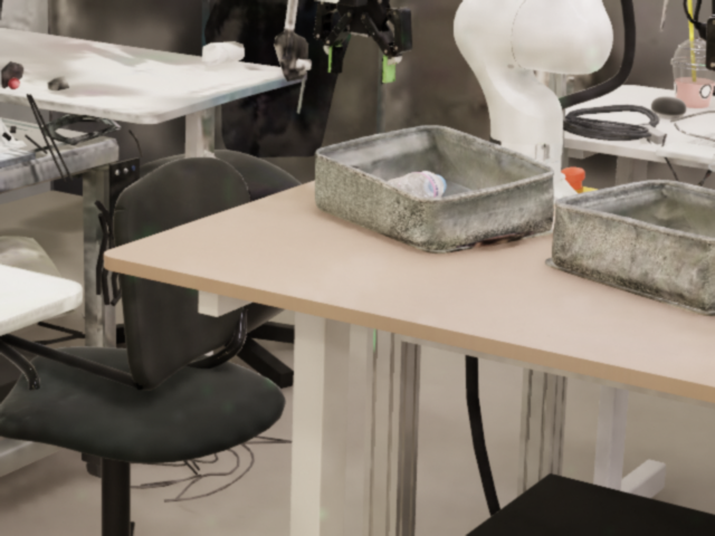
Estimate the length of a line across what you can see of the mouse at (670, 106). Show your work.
Actual size ≈ 6.7 cm
Edge pixels: (651, 106), (685, 106)
Size in pixels = 685 - 651 = 34 px
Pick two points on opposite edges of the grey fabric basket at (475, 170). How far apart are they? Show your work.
Actual size ≈ 33.1 cm
Edge pixels: (315, 189), (553, 189)
Size in pixels = 553 - 315 = 238 px
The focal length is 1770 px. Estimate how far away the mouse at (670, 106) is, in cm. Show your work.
Distance = focal length * actual size / size in pixels = 1770 * 6.7 / 34 = 348.8 cm
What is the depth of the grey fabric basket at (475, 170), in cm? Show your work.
Distance = focal length * actual size / size in pixels = 1770 * 33.1 / 238 = 246.2 cm
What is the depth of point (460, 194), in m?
2.266
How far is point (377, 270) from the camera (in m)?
2.193
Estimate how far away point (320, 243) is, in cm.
230.4
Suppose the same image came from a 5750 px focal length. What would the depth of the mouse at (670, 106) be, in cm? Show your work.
Distance = focal length * actual size / size in pixels = 5750 * 6.7 / 34 = 1133.1 cm
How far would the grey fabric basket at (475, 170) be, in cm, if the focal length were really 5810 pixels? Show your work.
Distance = focal length * actual size / size in pixels = 5810 * 33.1 / 238 = 808.0 cm
